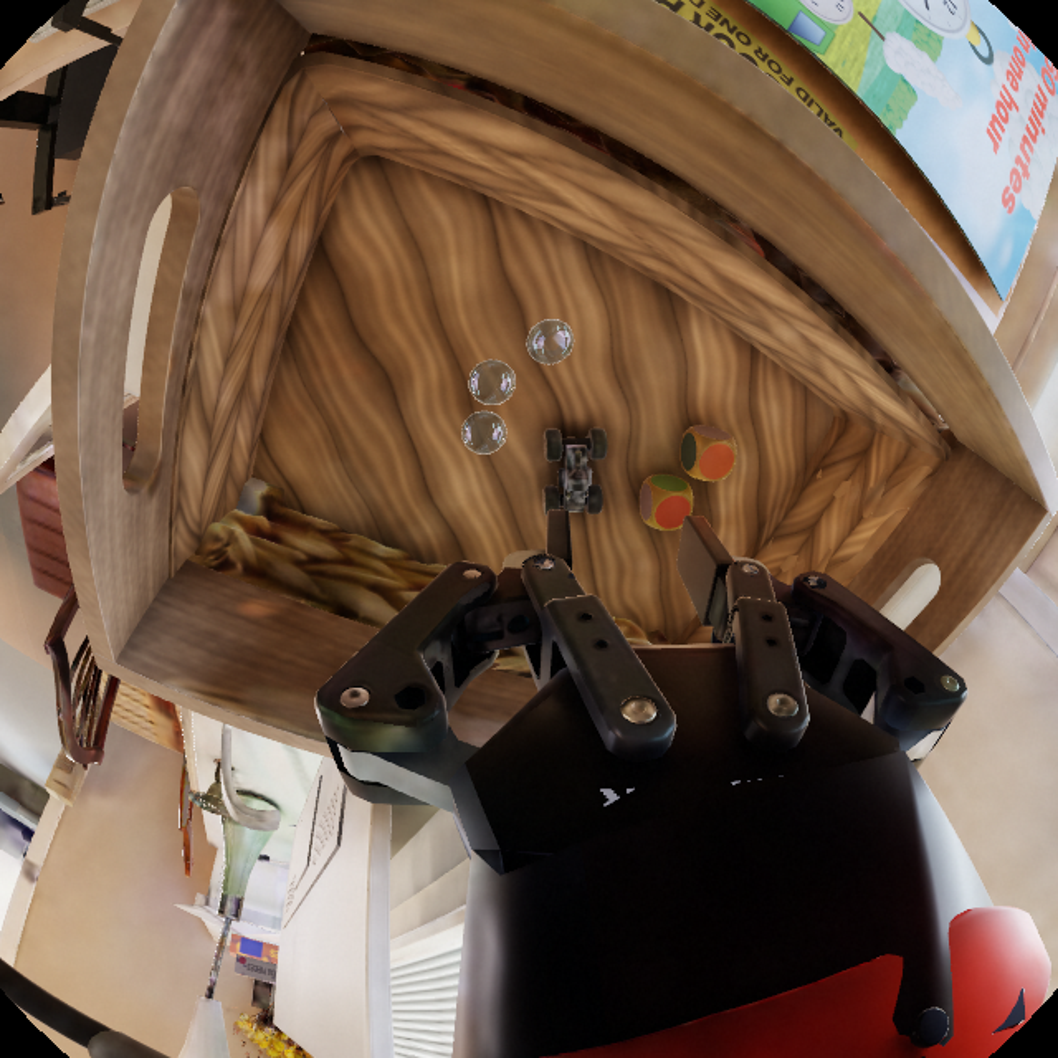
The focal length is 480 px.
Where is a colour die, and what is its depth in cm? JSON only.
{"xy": [668, 498], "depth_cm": 19.8}
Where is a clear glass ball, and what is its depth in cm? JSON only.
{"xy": [486, 430], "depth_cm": 18.6}
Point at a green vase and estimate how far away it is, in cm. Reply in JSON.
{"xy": [237, 842], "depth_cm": 66.1}
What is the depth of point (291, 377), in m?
0.17
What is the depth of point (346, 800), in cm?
29.7
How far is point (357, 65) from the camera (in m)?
0.07
